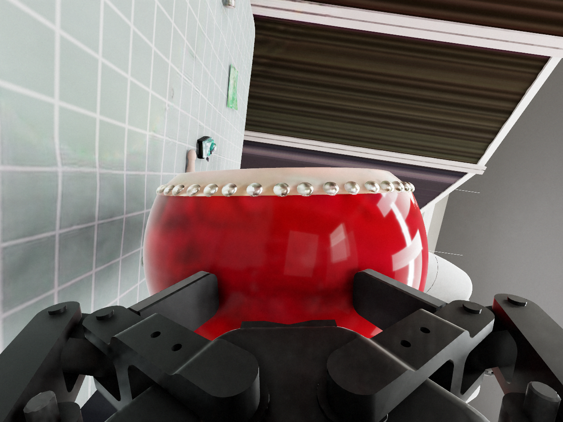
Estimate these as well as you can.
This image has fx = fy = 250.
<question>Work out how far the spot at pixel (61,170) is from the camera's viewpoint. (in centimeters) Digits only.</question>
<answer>17.9</answer>
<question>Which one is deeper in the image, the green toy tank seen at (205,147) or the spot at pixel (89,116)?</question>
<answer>green toy tank seen at (205,147)</answer>
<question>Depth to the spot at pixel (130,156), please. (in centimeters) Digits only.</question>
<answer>25.9</answer>
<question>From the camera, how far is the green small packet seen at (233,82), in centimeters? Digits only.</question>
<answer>60.3</answer>
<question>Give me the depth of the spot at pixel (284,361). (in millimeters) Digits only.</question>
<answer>64</answer>
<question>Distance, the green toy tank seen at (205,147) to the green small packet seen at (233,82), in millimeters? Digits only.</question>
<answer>262</answer>
